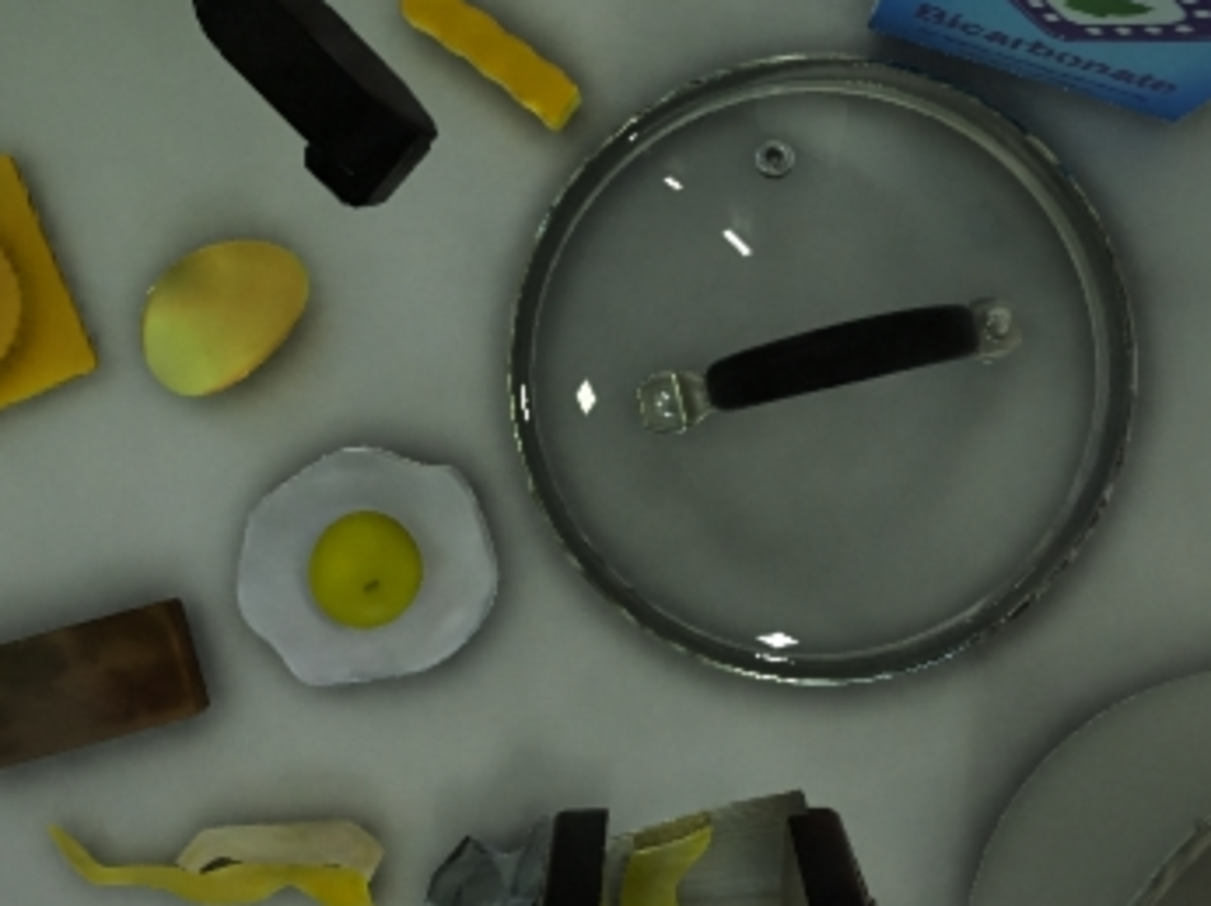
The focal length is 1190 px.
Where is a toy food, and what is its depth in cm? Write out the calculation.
Location: (229, 292)
Edges: (154, 377), (283, 248)
Size in pixels = sqrt((283 - 154)^2 + (377 - 248)^2) = 182 px
Actual size ≈ 5.0 cm
Distance from the camera = focal length * actual size / size in pixels = 1190 * 5.0 / 182 = 32.7 cm
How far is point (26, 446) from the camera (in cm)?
32.9
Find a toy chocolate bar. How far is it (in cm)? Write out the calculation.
Location: (103, 666)
Edges: (53, 629), (85, 744)
Size in pixels = sqrt((85 - 53)^2 + (744 - 629)^2) = 119 px
Actual size ≈ 3.2 cm
Distance from the camera = focal length * actual size / size in pixels = 1190 * 3.2 / 119 = 32.0 cm
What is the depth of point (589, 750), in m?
0.331
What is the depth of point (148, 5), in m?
0.328
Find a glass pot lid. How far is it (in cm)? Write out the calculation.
Location: (785, 480)
Edges: (822, 53), (822, 684)
Size in pixels = 684 - 53 = 631 px
Actual size ≈ 16.9 cm
Distance from the camera = focal length * actual size / size in pixels = 1190 * 16.9 / 631 = 31.9 cm
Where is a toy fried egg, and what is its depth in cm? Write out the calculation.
Location: (397, 596)
Edges: (238, 566), (497, 566)
Size in pixels = 497 - 238 = 259 px
Actual size ≈ 7.0 cm
Distance from the camera = focal length * actual size / size in pixels = 1190 * 7.0 / 259 = 32.2 cm
